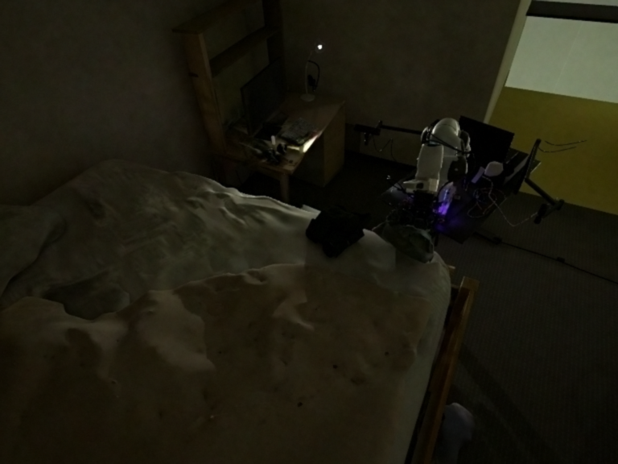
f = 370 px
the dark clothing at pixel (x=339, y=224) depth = 5 ft
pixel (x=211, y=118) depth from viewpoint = 9 ft
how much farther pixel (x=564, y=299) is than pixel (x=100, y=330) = 5 ft
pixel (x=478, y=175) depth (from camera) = 7 ft
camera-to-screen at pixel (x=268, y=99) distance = 10 ft
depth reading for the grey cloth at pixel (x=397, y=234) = 4 ft
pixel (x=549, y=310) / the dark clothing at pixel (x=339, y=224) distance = 7 ft
